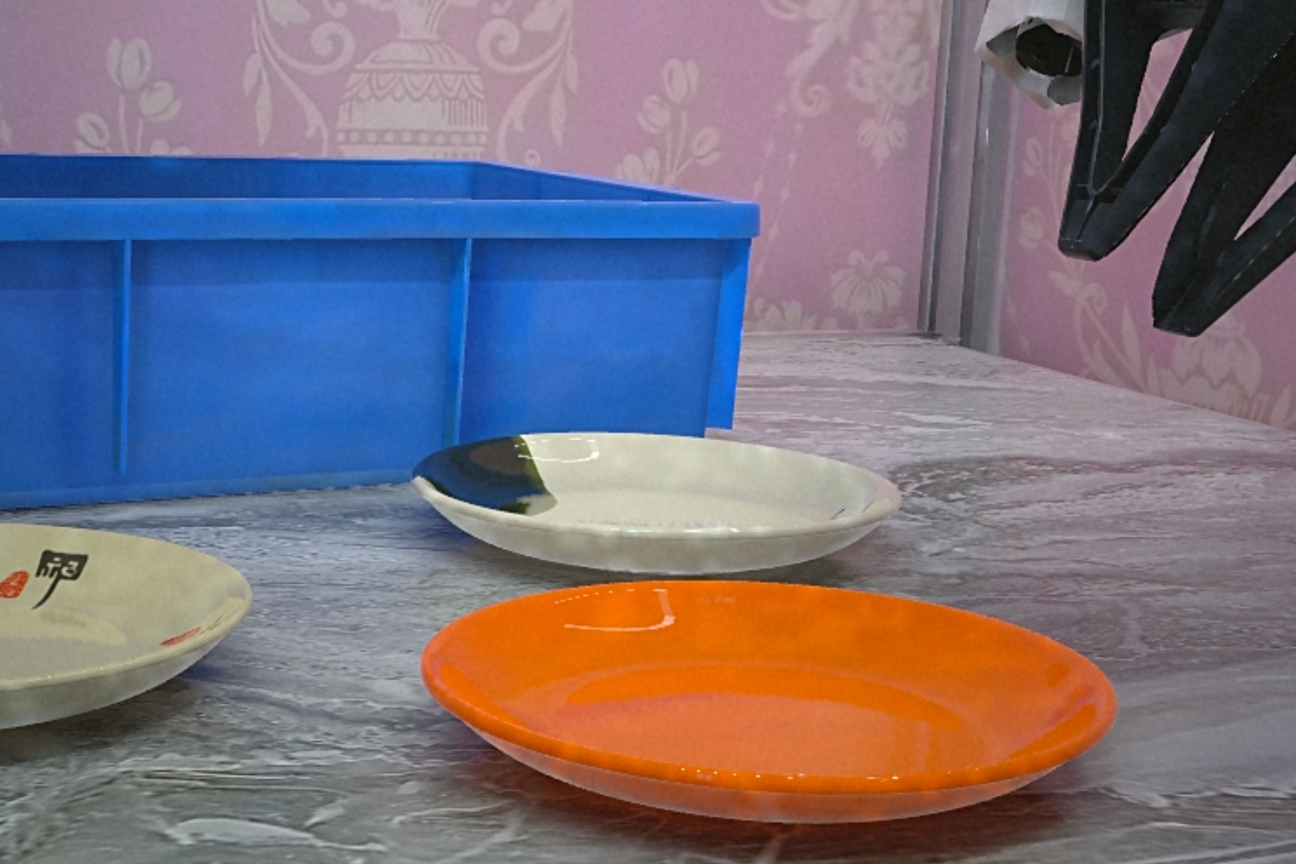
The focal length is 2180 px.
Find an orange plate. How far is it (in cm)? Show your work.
Location: (888, 739)
Endpoints: (421, 675), (1111, 728)
Size in pixels = √((1111 - 421)² + (728 - 675)²) = 692 px
Real size ≈ 14.3 cm
Distance = focal length · real size / size in pixels = 2180 · 14.3 / 692 = 45.0 cm
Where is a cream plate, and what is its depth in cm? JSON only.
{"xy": [42, 626], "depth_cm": 53.7}
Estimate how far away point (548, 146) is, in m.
1.135
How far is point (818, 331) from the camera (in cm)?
122.5
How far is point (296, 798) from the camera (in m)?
0.439
